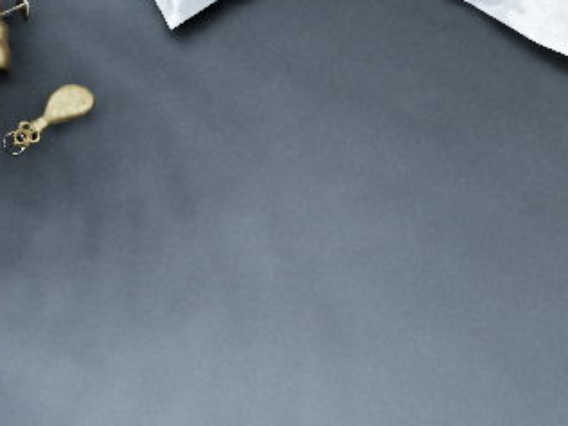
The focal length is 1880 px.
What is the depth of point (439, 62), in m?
0.66
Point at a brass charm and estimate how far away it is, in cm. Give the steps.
Position in the image: (63, 101)
Opposite edges: (1, 143), (89, 90)
Span in the image = √((89 - 1)² + (143 - 90)²) = 103 px
True span ≈ 3.4 cm
Depth = focal length × true span / span in the image = 1880 × 3.4 / 103 = 62.1 cm
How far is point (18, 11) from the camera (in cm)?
64.4
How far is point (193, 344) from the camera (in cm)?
60.5
